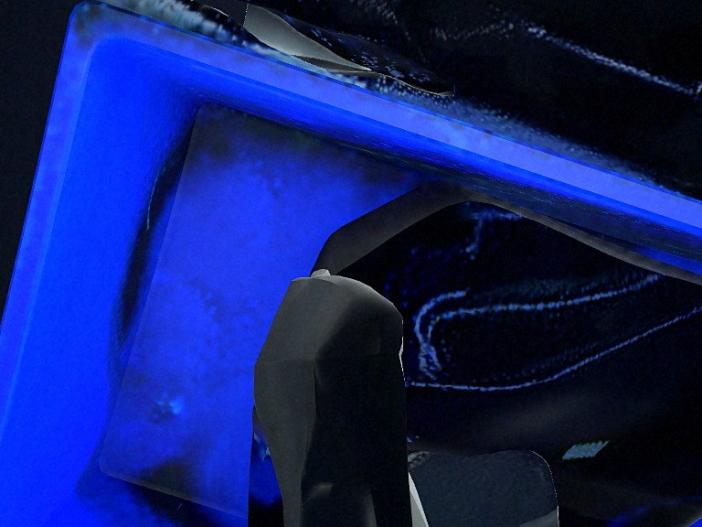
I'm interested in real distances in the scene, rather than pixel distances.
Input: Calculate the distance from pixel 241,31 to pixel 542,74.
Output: 219 mm.
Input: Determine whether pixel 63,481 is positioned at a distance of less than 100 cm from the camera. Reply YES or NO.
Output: YES.
